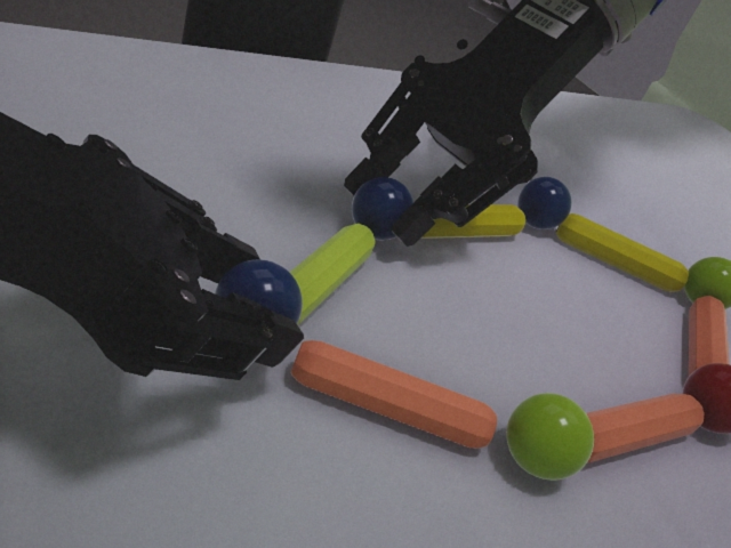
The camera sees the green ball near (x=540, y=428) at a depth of 25.8 cm.
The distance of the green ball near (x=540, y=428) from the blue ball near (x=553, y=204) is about 19.8 cm.
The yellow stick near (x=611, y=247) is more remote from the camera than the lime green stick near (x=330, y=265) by 11.3 cm.
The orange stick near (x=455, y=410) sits 26.6 cm from the camera.
